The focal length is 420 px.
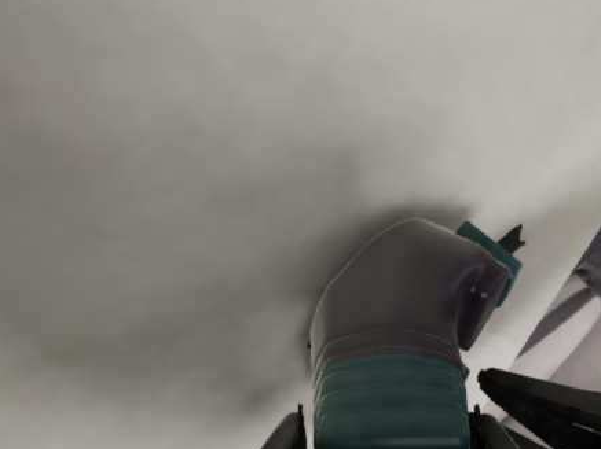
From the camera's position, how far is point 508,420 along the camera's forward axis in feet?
4.527

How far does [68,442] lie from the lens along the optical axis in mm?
132

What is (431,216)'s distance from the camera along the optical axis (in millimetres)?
141

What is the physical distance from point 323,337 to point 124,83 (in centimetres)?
6.4

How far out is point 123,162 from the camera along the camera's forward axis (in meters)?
0.082

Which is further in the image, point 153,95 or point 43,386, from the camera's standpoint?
point 43,386

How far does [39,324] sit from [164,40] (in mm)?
66

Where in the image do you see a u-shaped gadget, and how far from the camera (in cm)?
(443, 293), 10.3 cm

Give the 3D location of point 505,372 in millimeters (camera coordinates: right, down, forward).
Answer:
(76, 54, 141)

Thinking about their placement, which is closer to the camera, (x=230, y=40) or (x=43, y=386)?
(x=230, y=40)

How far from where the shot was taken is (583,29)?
0.368 ft

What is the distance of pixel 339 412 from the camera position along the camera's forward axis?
7.9cm

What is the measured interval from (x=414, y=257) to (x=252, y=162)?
4.9cm

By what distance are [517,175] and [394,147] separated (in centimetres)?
7.1

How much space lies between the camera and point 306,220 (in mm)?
114

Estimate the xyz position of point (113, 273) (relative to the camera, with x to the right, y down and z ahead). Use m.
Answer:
(-0.038, 0.011, 0.098)

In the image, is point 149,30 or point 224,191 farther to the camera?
point 224,191

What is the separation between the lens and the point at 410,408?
76 mm
